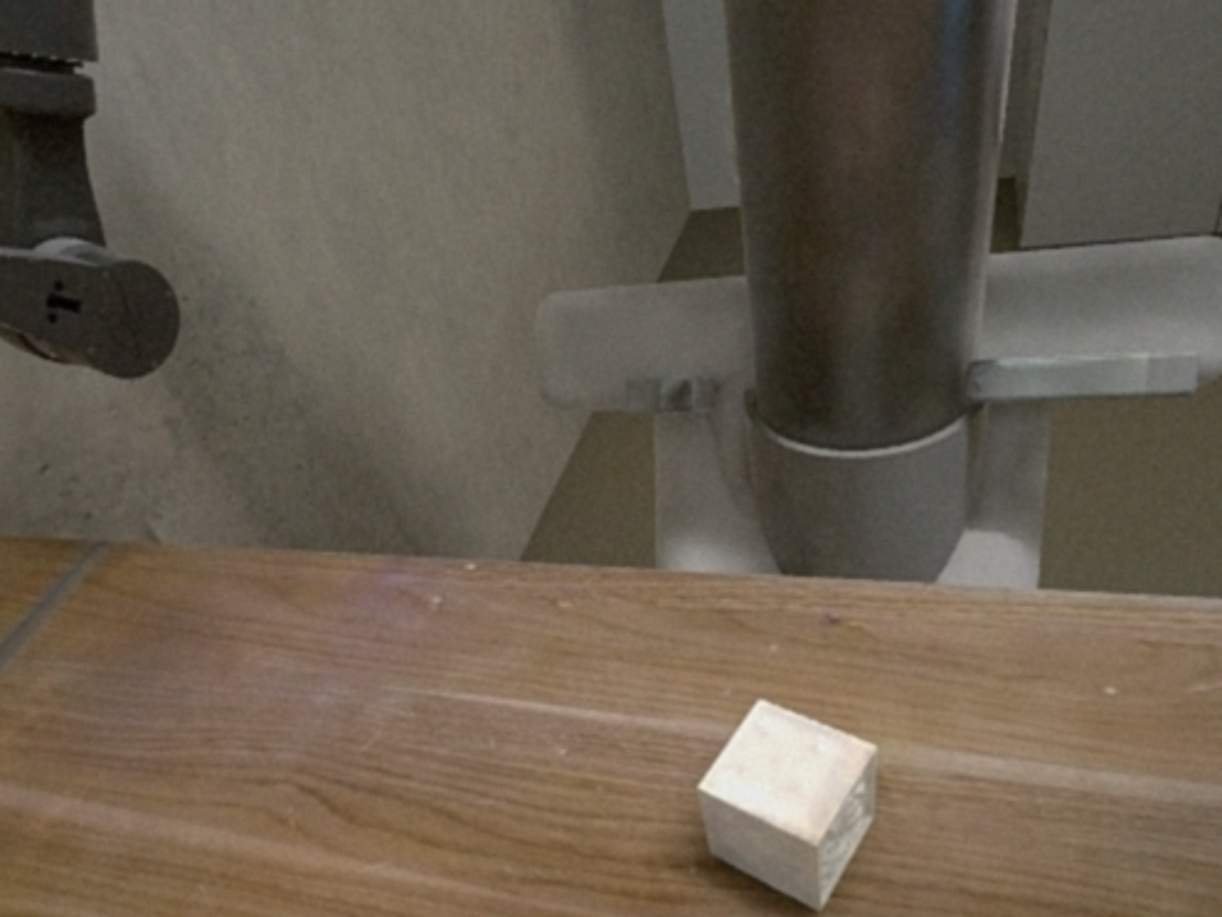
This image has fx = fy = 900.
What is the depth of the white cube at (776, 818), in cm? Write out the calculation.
Actual size ≈ 7.3 cm
Edges: (748, 872), (827, 724)
Size in pixels = √((827 - 748)² + (872 - 724)²) = 168 px
Distance from the camera = focal length · actual size / size in pixels = 900 · 7.3 / 168 = 39.1 cm
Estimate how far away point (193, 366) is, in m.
1.078
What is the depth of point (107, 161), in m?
0.954
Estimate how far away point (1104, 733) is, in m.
0.395
